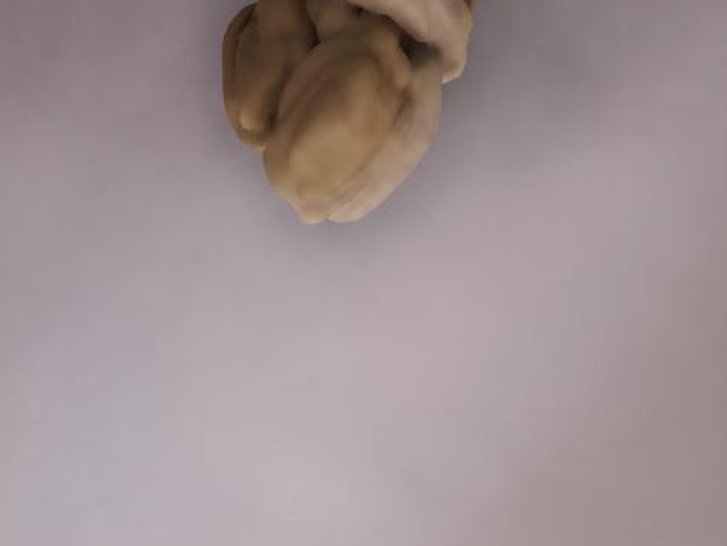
> Depth to point x=449, y=40, please. No need to be exact.
~72 centimeters
> Determine whether point x=357, y=150 is located at a distance greater than 50 centimeters from the camera. (Y/N)
Y
> camera to point x=244, y=135 distance pls
No need to be exact.
~74 centimeters
> How far does point x=407, y=46 sit from point x=449, y=40? No need to be exact.
~1 centimeter
